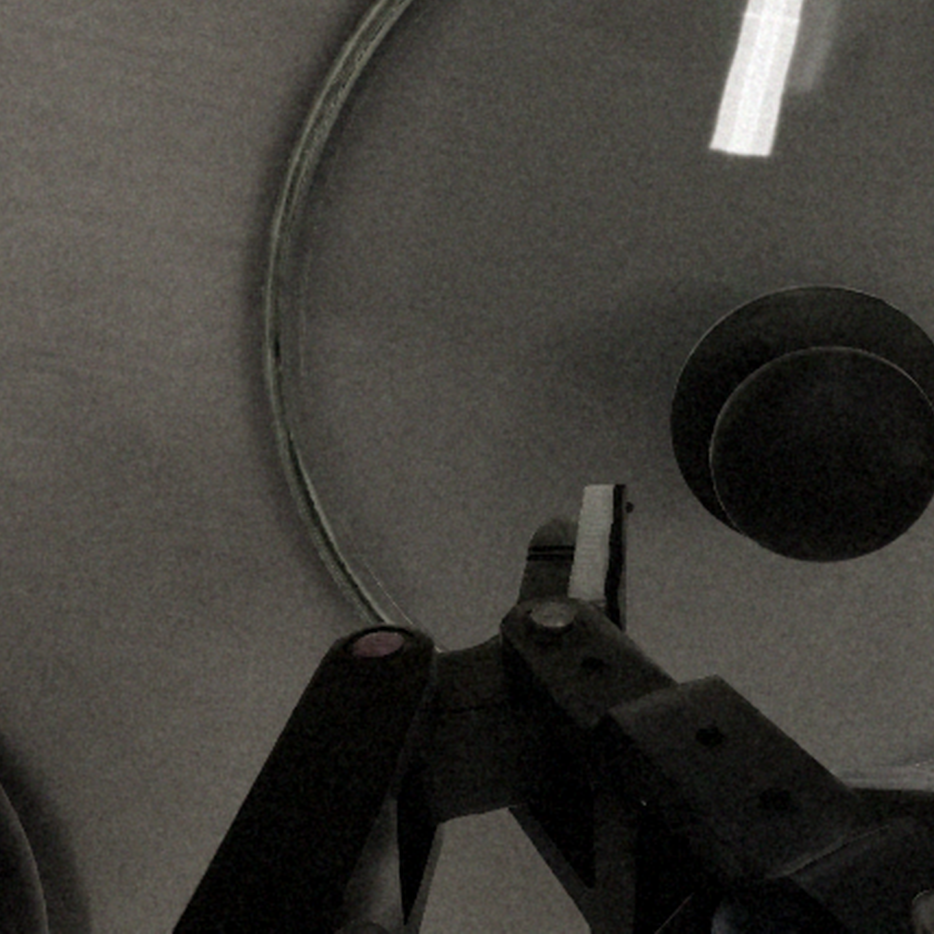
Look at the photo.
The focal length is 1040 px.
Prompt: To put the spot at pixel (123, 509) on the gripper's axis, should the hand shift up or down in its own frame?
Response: down

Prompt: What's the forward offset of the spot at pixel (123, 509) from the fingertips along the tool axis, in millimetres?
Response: roughly 84 mm

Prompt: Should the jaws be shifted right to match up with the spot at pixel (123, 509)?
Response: no

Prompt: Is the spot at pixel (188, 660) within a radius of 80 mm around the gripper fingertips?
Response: no

